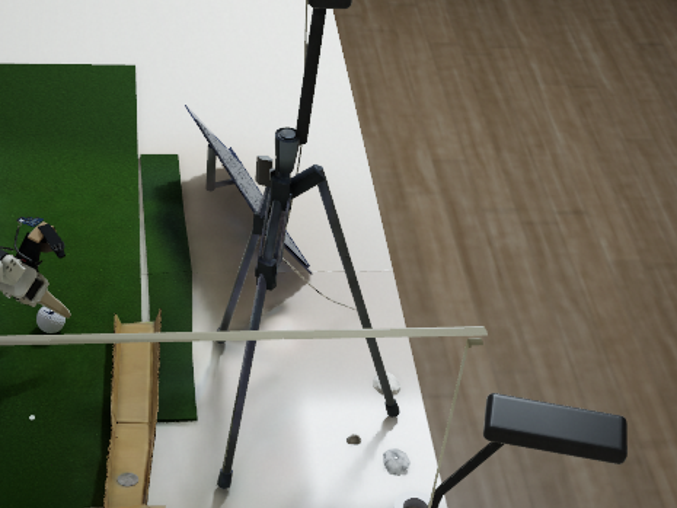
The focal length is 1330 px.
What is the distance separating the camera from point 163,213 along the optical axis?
2235 millimetres

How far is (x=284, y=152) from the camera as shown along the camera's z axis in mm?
1587

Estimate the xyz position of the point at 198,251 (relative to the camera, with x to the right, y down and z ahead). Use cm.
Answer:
(-22.9, -0.5, 218.2)

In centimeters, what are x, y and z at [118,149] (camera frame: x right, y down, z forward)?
(-38.7, -18.5, 235.4)

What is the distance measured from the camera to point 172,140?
2.399m

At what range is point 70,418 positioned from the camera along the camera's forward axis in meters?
1.879

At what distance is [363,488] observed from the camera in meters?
1.844

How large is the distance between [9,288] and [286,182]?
0.492m

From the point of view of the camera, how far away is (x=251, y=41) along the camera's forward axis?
2668 mm

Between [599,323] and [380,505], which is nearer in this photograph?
[380,505]

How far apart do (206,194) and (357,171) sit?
0.920 feet

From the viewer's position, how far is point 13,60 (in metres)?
2.538

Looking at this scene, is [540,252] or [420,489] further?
[540,252]

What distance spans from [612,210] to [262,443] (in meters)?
1.915

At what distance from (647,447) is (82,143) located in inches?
55.85

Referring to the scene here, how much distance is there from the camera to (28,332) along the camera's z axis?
1.997 meters

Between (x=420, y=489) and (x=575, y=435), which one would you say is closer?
(x=575, y=435)
